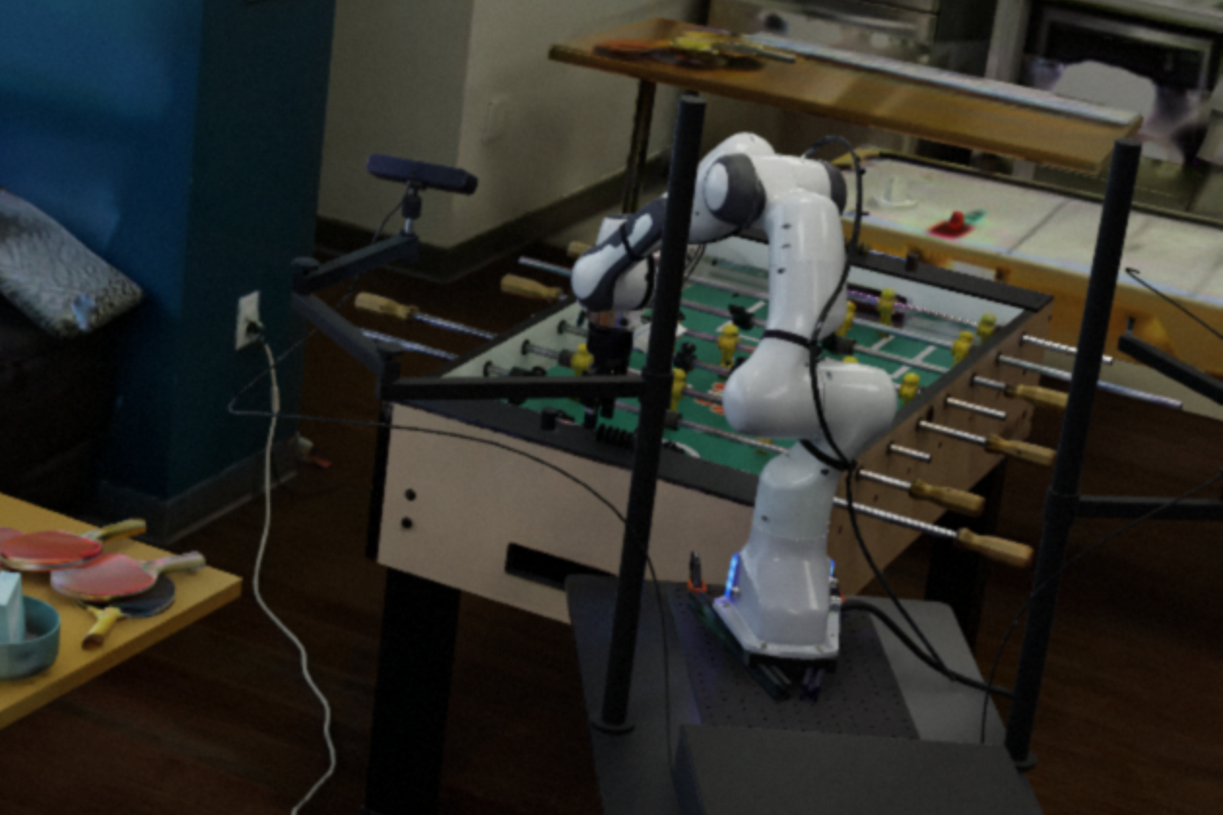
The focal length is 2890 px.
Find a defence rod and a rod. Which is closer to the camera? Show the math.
Defence rod: at (919, 491), depth ≈ 480.7 cm
Rod: at (1022, 392), depth ≈ 531.9 cm
Depths: 480.7 < 531.9
Closer: defence rod
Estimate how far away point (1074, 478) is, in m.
3.830
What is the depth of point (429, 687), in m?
5.024
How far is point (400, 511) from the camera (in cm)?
490.3
